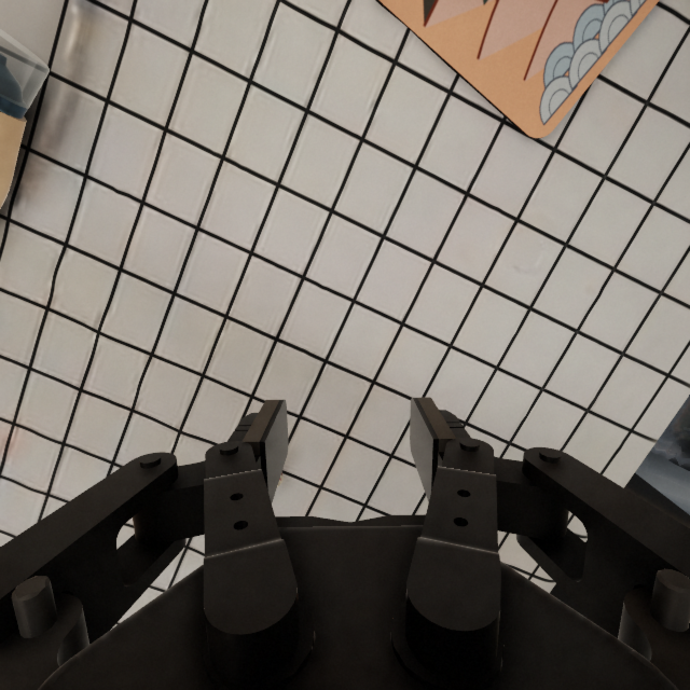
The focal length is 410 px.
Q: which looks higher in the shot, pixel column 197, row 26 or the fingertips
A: pixel column 197, row 26
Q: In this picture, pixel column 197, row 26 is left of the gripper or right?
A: left
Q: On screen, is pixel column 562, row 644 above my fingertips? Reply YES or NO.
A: NO
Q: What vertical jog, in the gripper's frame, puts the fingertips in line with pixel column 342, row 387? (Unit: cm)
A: down: 3.4 cm
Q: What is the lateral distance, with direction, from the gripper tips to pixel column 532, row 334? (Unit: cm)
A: right: 13.0 cm
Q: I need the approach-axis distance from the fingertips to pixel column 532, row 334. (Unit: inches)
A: 5.7 in
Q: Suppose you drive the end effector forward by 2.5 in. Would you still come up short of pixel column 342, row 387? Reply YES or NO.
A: YES
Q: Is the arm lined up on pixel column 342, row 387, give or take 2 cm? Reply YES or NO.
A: NO
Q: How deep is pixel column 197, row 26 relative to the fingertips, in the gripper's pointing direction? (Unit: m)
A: 0.141 m
